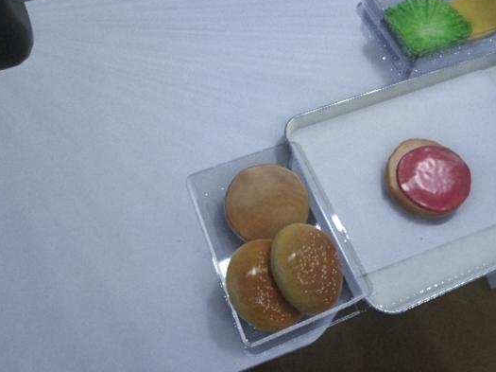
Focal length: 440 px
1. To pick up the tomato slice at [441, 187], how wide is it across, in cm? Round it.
Around 8 centimeters across.
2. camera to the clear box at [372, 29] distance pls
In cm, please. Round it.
The clear box at [372, 29] sits about 59 centimeters away.
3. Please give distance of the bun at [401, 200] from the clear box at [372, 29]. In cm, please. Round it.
Looks like 24 centimeters.
